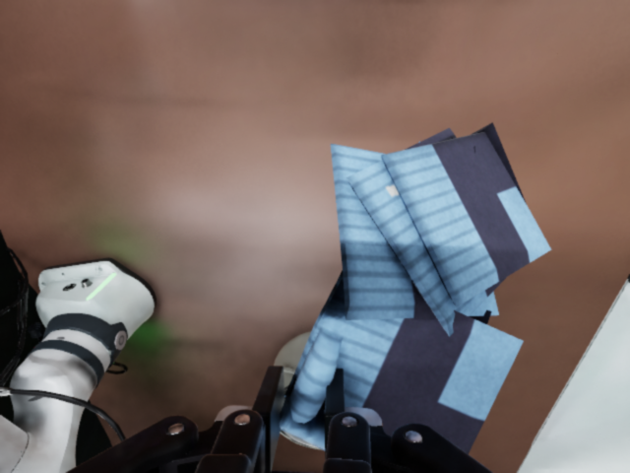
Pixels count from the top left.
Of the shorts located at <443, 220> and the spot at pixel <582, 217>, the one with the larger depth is the spot at pixel <582, 217>.
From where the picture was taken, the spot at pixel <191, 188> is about 61.3 centimetres away.
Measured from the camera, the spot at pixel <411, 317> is 14.9 centimetres away.
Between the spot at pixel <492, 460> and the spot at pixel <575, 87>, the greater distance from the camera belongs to the spot at pixel <492, 460>.
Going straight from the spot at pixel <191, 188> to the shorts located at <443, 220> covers 53.5 centimetres.
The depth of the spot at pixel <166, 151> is 58.0 centimetres.
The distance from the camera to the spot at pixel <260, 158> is 58.1 centimetres.
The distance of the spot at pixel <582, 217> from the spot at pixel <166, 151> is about 72.6 centimetres.
